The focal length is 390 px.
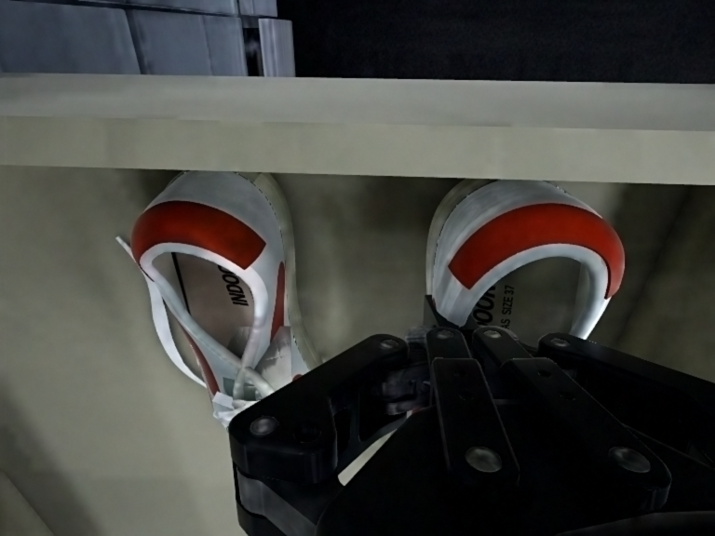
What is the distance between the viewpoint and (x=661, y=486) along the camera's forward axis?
63 millimetres

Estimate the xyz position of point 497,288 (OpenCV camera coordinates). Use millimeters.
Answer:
(62, 9, 172)

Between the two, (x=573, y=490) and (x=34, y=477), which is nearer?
(x=573, y=490)

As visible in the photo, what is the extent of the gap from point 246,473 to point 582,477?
0.215 ft

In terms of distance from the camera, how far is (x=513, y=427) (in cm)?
8.5

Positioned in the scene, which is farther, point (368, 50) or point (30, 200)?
point (368, 50)

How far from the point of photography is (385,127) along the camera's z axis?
0.096m

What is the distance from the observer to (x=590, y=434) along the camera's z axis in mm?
74

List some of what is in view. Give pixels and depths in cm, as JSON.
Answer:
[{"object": "white shoe", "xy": [218, 237], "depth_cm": 14.8}]

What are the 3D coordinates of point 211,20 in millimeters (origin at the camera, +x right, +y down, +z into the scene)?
(-174, -295, 465)

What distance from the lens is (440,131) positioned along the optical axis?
96 mm

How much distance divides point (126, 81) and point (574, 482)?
20.6 centimetres

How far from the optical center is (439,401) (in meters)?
0.085

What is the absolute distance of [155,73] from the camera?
0.353 m

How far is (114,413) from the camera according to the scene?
1.044 ft

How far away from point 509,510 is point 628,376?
2.32 inches

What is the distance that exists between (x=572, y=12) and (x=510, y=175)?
0.875 meters

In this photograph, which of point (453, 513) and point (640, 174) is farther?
point (640, 174)
